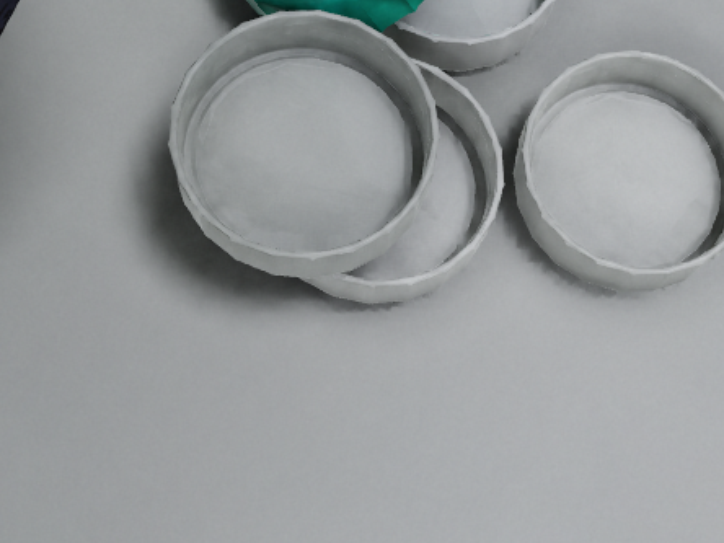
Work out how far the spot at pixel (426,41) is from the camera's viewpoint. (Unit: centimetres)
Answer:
22.5
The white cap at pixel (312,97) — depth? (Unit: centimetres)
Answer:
21.8
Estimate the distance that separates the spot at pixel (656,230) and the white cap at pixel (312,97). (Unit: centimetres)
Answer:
6.2
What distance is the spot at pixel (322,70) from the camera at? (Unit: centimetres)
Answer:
21.9
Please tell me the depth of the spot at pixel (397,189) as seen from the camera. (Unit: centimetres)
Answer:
21.4
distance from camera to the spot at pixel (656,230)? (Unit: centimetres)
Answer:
22.9
